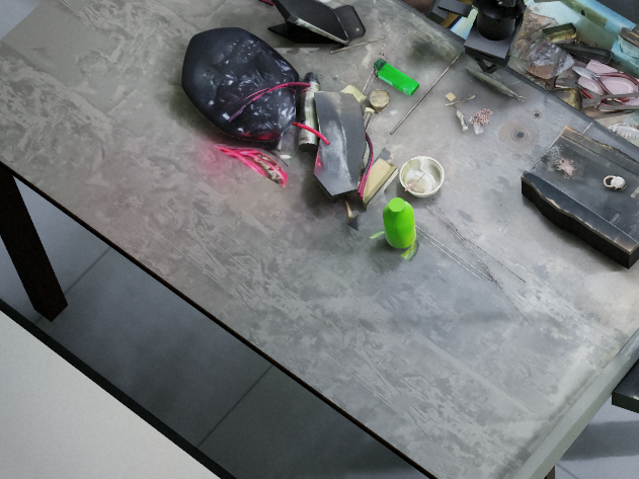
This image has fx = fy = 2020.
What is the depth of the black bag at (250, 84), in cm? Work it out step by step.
Real span ≈ 18.0 cm
Opposite edges: (181, 76), (295, 90)
Apparent span = √((295 - 181)² + (90 - 76)²) = 115 px
Distance from the camera = focal length · real span / apparent span = 2020 · 18.0 / 115 = 316.2 cm
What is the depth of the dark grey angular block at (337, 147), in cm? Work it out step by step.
Real span ≈ 7.3 cm
Opposite edges: (318, 147), (366, 147)
Apparent span = 366 - 318 = 48 px
Distance from the camera = focal length · real span / apparent span = 2020 · 7.3 / 48 = 307.2 cm
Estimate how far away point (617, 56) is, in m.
3.31
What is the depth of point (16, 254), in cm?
356.3
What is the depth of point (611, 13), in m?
3.30
